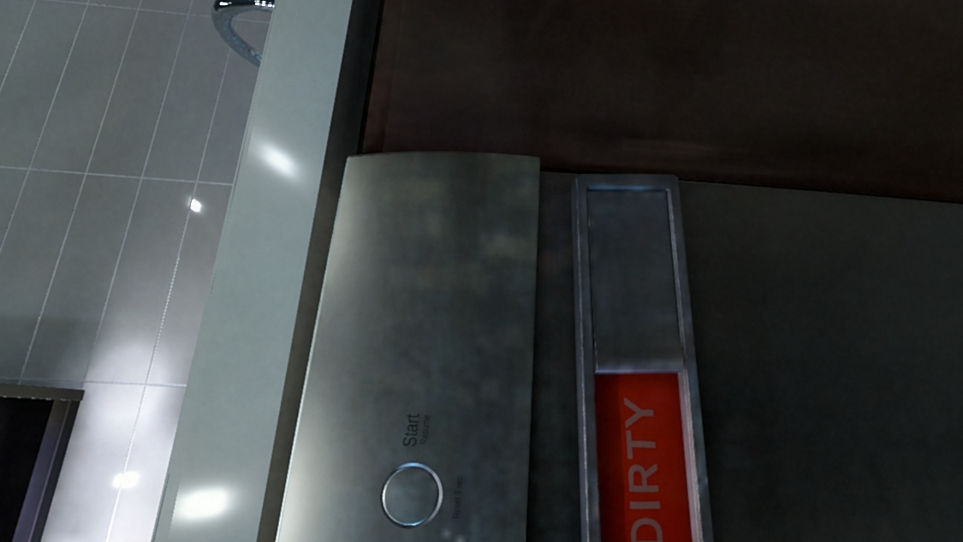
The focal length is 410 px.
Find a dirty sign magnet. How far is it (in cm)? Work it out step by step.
Pixel: (638, 500)
Edges: (576, 395), (699, 392)
Apparent span = √((699 - 576)² + (395 - 392)²) = 123 px
Actual span ≈ 4.9 cm
Distance from the camera = focal length × actual span / apparent span = 410 × 4.9 / 123 = 16.3 cm
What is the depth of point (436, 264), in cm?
17.2
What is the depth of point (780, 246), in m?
0.201
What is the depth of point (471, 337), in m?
0.163
